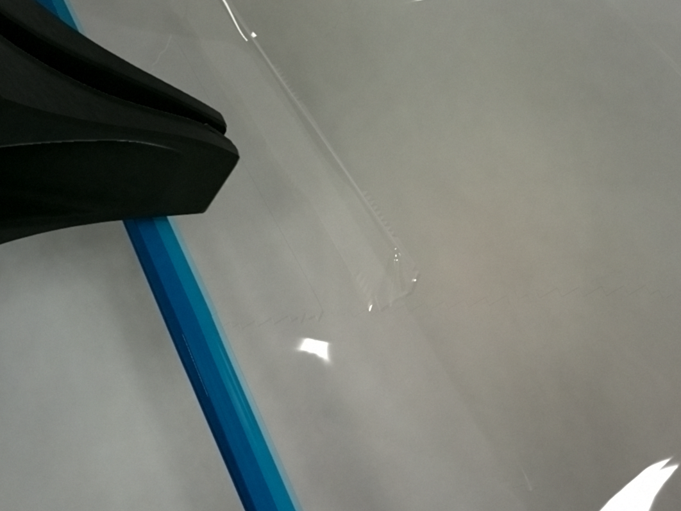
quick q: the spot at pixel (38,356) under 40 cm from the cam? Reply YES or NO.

YES

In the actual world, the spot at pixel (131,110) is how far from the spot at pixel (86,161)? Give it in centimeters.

1.5 cm

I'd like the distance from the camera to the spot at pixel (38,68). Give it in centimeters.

20.6 cm

